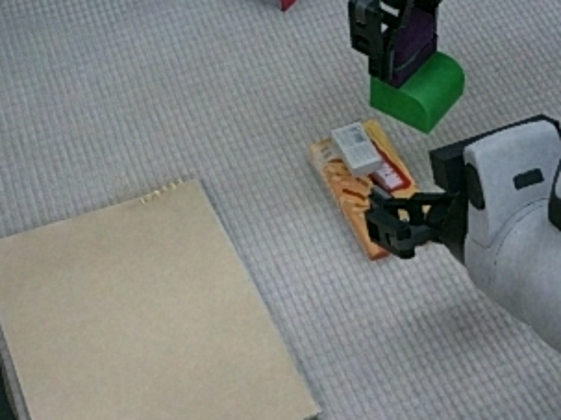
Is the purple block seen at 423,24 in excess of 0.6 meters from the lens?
yes
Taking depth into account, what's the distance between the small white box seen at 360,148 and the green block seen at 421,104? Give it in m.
0.120
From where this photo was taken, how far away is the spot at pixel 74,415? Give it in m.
0.959
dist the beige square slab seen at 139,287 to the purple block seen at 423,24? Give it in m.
0.343
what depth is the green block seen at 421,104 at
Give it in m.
0.998
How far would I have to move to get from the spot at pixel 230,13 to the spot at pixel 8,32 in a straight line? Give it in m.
0.239
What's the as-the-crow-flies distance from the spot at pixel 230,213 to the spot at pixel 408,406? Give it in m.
0.264
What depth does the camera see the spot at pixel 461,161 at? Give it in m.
0.769
